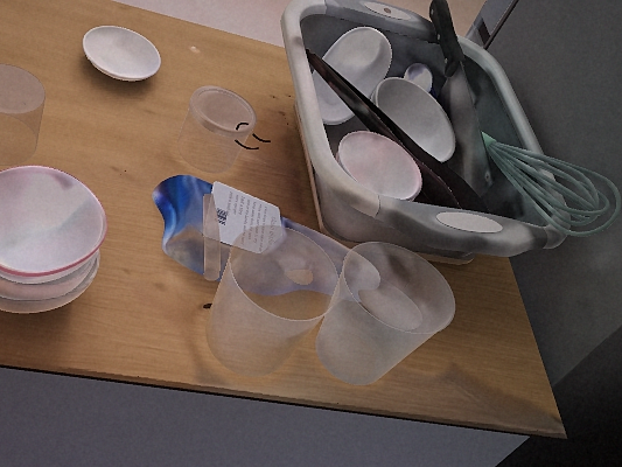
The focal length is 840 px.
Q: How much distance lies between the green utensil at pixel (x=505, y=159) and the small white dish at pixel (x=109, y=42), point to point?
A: 461 millimeters
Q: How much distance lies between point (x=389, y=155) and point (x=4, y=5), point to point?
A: 460 millimeters
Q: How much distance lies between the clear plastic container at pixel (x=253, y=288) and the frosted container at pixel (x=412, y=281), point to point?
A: 144 millimeters
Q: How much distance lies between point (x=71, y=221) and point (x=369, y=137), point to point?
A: 322 millimeters
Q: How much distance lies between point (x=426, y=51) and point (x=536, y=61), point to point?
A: 131 millimeters
